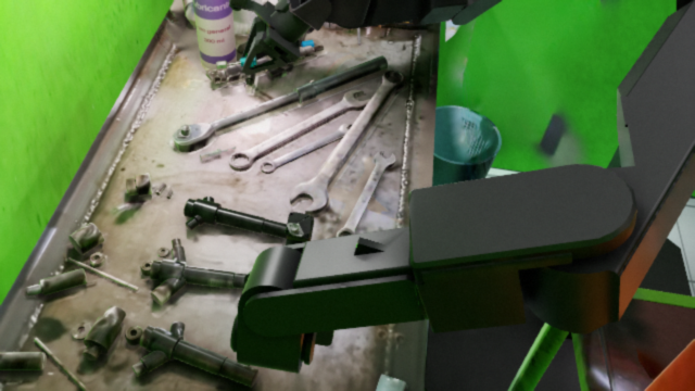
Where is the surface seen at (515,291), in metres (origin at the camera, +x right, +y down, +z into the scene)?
(0.127, 0.073, 0.490)

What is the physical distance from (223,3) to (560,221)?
782 mm

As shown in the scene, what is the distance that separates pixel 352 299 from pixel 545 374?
96.6cm

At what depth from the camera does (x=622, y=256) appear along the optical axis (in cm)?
45.7

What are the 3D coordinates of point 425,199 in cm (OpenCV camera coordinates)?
(6.2, 0.3, 51.7)

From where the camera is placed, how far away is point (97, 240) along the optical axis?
88.6 cm

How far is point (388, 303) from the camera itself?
20.59 inches

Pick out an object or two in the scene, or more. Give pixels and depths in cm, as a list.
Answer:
- grey ratchet wrench (201,130): 104.2 cm
- fuel injector (160,269): 84.8 cm
- large silver wrench (317,181): 99.7 cm

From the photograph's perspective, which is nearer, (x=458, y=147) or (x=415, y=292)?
(x=415, y=292)

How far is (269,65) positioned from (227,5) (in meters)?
0.127

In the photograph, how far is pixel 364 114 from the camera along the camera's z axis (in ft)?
3.616

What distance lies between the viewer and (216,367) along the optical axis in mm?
773

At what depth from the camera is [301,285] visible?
53.3cm

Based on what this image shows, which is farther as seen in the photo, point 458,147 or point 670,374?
point 458,147

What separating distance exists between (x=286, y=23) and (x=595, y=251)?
27.46 inches

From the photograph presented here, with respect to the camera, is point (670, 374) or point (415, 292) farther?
point (670, 374)

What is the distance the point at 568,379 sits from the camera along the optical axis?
1.347m

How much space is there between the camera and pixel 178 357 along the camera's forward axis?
78.2 cm
